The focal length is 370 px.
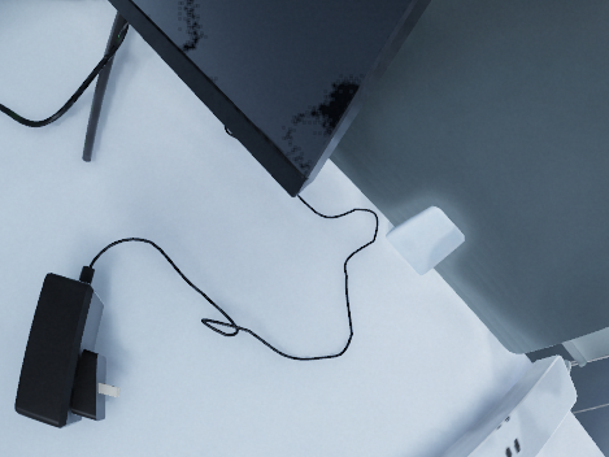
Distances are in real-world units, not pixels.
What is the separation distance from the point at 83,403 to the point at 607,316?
359 mm

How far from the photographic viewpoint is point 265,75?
0.504 ft

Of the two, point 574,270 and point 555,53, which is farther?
point 574,270

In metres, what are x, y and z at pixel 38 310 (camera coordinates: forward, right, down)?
(0.172, -0.150, 0.050)

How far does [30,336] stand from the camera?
0.164 m

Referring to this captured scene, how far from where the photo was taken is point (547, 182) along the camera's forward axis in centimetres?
20.7

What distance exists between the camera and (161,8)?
0.176 metres

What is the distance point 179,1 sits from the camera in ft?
0.528

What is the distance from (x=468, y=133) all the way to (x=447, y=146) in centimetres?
2.0

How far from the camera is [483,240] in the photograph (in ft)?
0.885

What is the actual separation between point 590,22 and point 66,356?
1.091ft

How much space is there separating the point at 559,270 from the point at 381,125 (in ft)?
0.582

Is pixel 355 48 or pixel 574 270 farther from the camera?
pixel 574 270

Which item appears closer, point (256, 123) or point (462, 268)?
point (256, 123)

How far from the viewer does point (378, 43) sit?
10.5 cm

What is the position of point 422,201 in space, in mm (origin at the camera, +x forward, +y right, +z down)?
(291, 95, -21)

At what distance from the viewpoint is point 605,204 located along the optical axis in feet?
0.600
